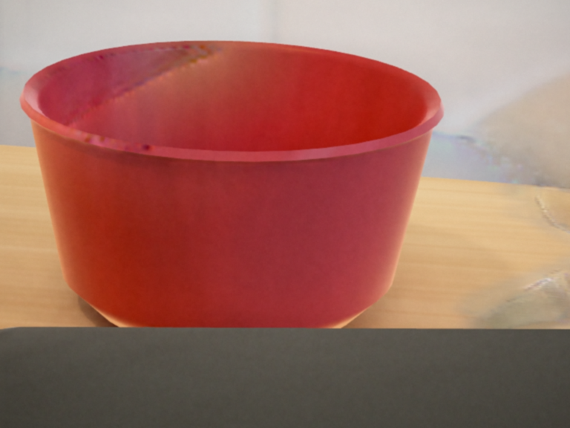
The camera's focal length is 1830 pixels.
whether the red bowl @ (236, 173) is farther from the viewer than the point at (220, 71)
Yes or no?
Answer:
No
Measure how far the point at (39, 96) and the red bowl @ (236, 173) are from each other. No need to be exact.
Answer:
3 inches
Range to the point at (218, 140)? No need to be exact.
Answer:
20 inches
